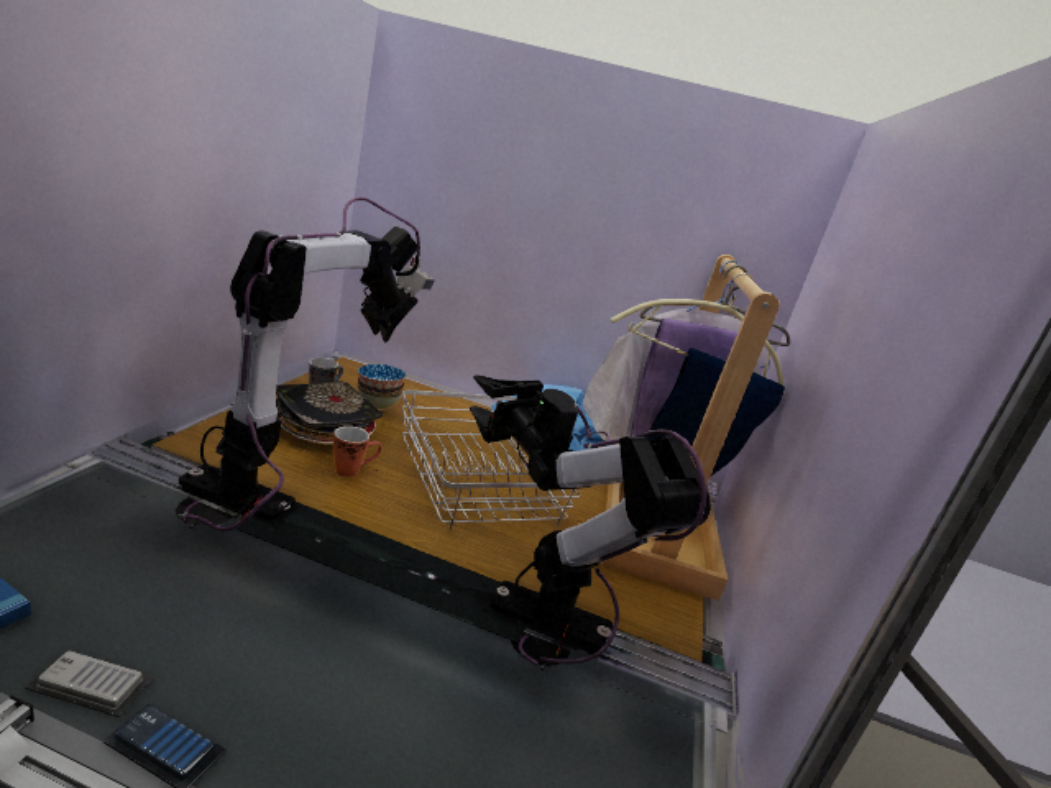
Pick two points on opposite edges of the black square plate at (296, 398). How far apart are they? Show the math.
Actual size ≈ 19.0 cm
Edges: (286, 406), (369, 402)
Apparent size = √((369 - 286)² + (406 - 402)²) = 83 px
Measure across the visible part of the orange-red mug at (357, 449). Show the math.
Actual size ≈ 8.8 cm
Edges: (357, 428), (357, 471)
Apparent size = 471 - 428 = 43 px
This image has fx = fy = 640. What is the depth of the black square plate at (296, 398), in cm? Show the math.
Depth = focal length · actual size / apparent size = 640 · 19.0 / 83 = 146.5 cm
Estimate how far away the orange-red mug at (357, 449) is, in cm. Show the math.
Depth = focal length · actual size / apparent size = 640 · 8.8 / 43 = 131.0 cm
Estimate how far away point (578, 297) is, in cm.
169.9
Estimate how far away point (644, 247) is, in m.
1.61
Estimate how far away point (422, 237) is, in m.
1.76
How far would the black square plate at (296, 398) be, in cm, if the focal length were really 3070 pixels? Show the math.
Depth = focal length · actual size / apparent size = 3070 · 19.0 / 83 = 702.8 cm
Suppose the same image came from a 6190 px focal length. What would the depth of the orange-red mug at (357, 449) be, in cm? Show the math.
Depth = focal length · actual size / apparent size = 6190 · 8.8 / 43 = 1266.8 cm
